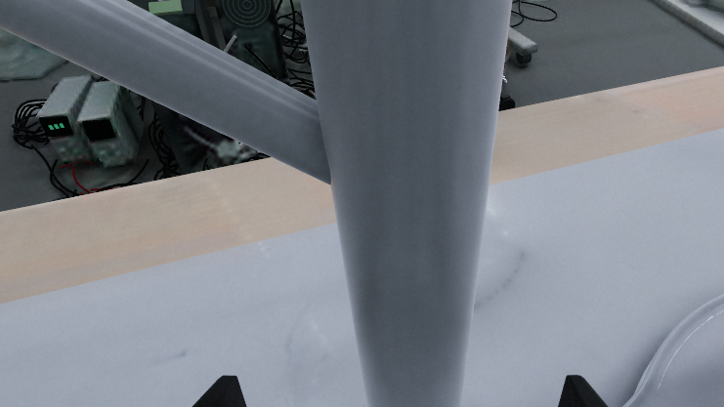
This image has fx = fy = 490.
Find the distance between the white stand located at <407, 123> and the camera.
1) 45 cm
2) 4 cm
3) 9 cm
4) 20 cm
2) 4 cm
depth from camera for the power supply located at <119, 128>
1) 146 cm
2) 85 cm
1) 146 cm
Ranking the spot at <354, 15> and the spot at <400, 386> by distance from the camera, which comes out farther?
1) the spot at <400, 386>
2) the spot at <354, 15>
1) the spot at <400, 386>
